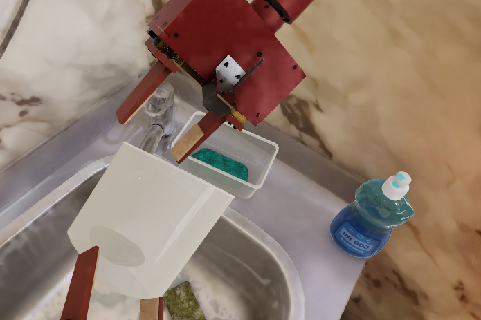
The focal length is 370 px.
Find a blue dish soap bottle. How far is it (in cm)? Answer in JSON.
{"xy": [365, 233], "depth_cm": 60.1}
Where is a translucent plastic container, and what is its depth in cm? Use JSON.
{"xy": [157, 213], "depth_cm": 31.0}
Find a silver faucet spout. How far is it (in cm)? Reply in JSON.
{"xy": [159, 122], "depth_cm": 70.3}
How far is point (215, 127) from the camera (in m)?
0.376
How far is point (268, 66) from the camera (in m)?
0.355
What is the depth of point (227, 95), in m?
0.323
